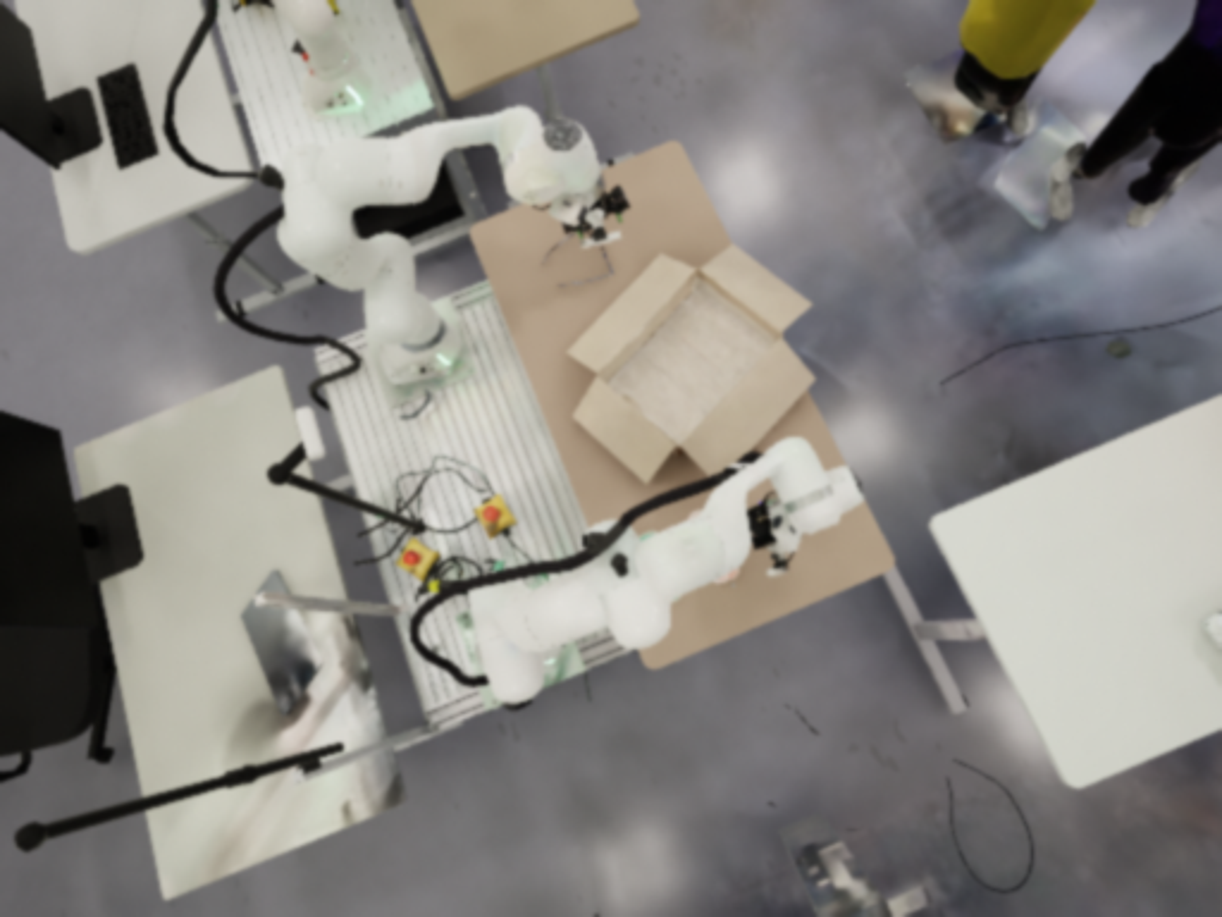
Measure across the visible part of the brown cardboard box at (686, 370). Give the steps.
True span ≈ 56.9 cm
Edge pixels: (611, 452), (775, 274)
Span in the image = √((775 - 611)² + (452 - 274)²) = 242 px
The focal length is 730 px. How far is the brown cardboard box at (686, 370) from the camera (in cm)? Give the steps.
Distance = focal length × true span / span in the image = 730 × 56.9 / 242 = 171.6 cm
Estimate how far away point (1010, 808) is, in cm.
225.6
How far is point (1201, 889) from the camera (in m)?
2.157
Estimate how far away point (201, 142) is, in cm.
224.8
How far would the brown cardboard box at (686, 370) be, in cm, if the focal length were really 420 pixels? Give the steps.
Distance = focal length × true span / span in the image = 420 × 56.9 / 242 = 98.8 cm
